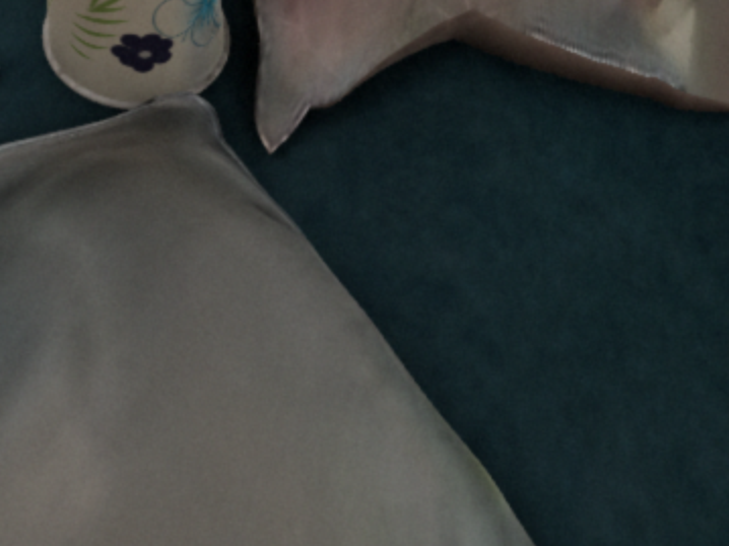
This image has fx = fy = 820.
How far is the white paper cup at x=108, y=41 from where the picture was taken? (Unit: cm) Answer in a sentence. The camera depth at the white paper cup at x=108, y=41 is 29.5 cm.
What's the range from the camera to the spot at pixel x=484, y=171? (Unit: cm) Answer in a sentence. The camera sees the spot at pixel x=484, y=171 at a depth of 34.6 cm.
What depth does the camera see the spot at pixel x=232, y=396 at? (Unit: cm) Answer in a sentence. The estimated depth of the spot at pixel x=232, y=396 from the camera is 24.3 cm.
